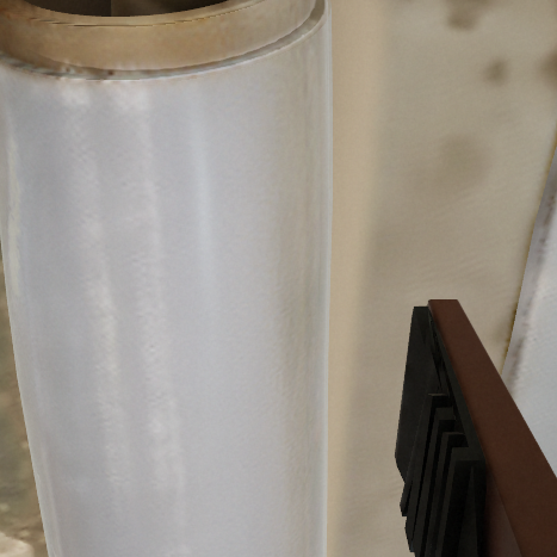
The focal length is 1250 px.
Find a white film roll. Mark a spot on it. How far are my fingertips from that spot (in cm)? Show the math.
Where the fingertips would meet: at (153, 378), depth ≈ 18.3 cm
White film roll: at (224, 291), depth ≈ 26.1 cm
Ahead = object depth − fingertip depth = 26.1 − 18.3 = 7.8 cm
Right of the fingertips ≈ 1.6 cm
Down from the fingertips ≈ -1.4 cm
Straight-line distance = √(ahead² + right² + down²) = √(7.8² + 1.6² + (-1.4)²) = 8.1 cm
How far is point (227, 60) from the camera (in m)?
0.24
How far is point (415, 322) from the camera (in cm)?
17.4
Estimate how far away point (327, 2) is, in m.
0.26
